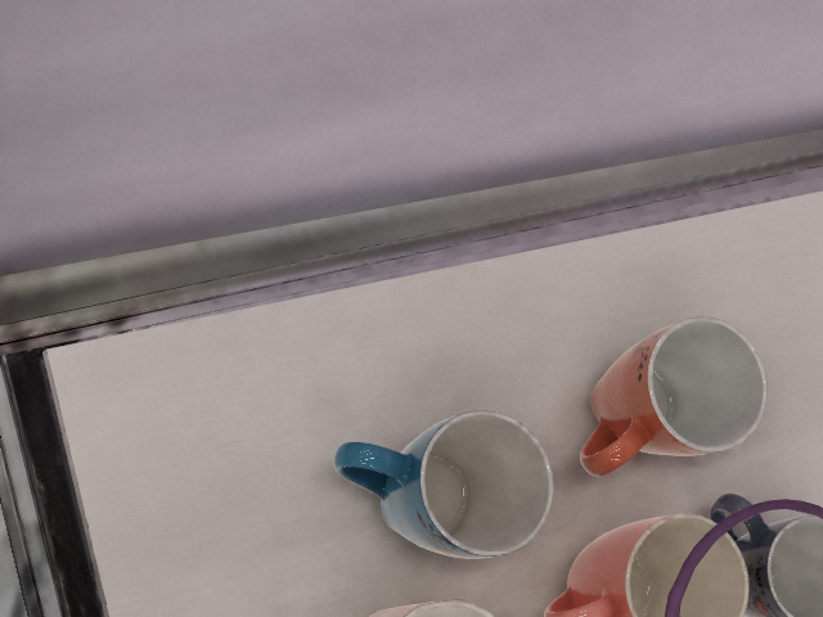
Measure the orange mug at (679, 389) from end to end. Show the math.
Real size ≈ 11.5 cm
Endpoints: (591, 407), (764, 372)
Size in the image = √((764 − 591)² + (407 − 372)²) = 177 px
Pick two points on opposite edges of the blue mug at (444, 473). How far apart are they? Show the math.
Real size ≈ 7.8 cm
Endpoints: (432, 425), (466, 559)
Size in the image = √((466 − 432)² + (559 − 425)²) = 138 px
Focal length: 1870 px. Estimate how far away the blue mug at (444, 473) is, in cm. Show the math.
Distance = focal length × real size / size in the image = 1870 × 7.8 / 138 = 105.7 cm
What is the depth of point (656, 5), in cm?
84.2
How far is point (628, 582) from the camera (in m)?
1.075
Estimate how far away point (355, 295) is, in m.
1.158
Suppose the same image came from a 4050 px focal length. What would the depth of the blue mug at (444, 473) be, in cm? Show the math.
Distance = focal length × real size / size in the image = 4050 × 7.8 / 138 = 228.9 cm
